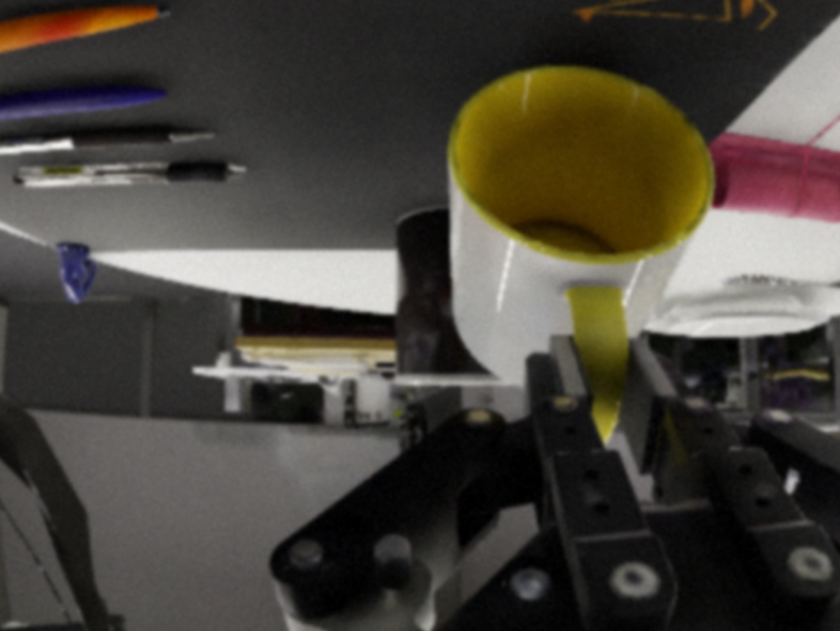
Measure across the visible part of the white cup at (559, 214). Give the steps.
True size ≈ 11.8 cm
Opposite edges: (492, 371), (620, 75)
Size in the image = √((620 - 492)² + (371 - 75)²) = 322 px
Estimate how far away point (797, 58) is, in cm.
18.8
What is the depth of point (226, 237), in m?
0.399
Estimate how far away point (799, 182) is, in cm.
26.6
